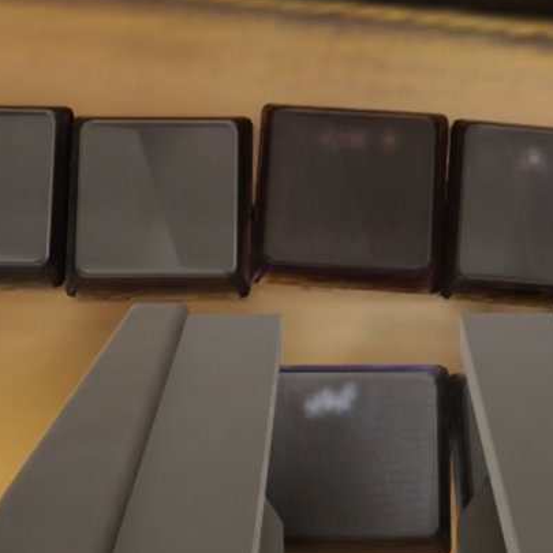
The width across the blank keycap near x=171, y=180 works out to 2 centimetres.
